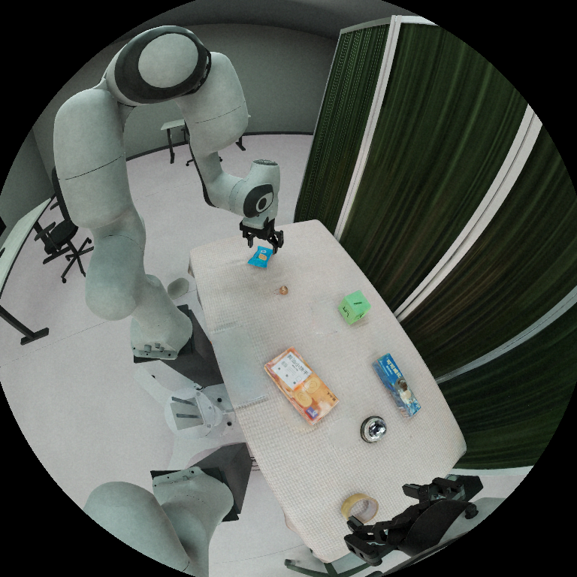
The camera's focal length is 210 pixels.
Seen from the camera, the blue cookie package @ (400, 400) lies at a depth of 48.9 centimetres.
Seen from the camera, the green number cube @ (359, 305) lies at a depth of 62.7 centimetres.
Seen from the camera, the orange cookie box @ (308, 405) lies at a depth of 47.3 centimetres.
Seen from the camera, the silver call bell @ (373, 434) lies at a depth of 42.9 centimetres.
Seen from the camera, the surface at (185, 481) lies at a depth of 29.8 centimetres.
